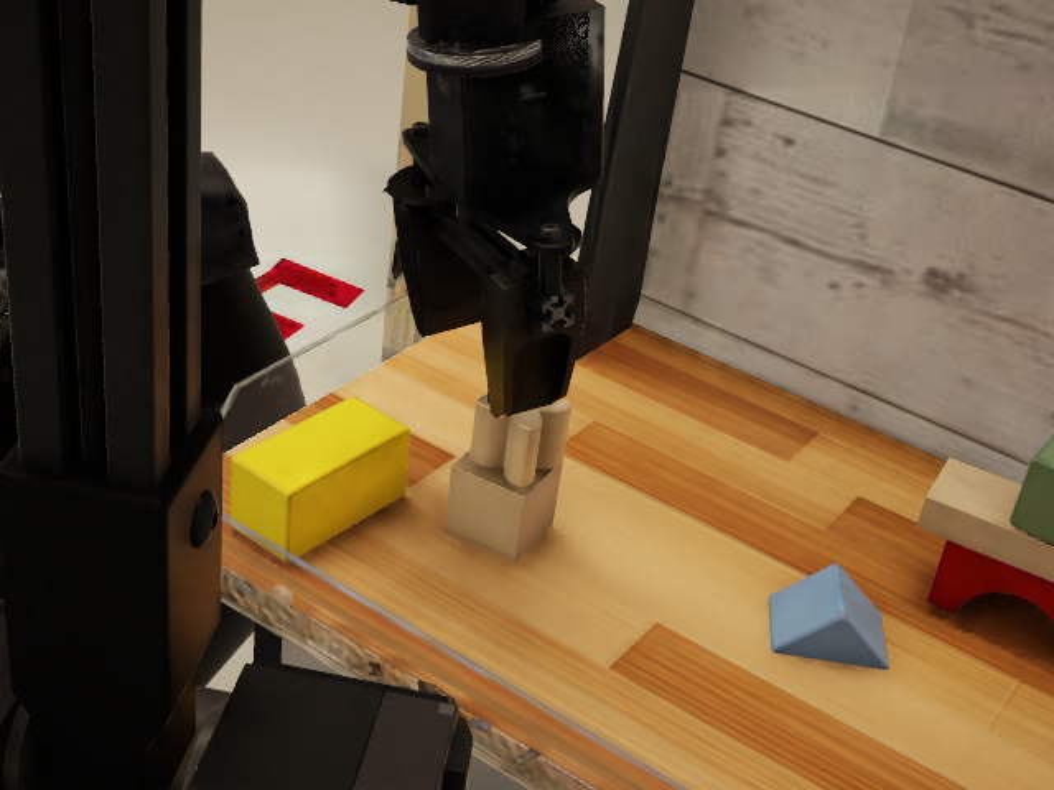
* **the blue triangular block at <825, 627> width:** 4.0 centimeters
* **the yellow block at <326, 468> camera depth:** 51.6 centimeters
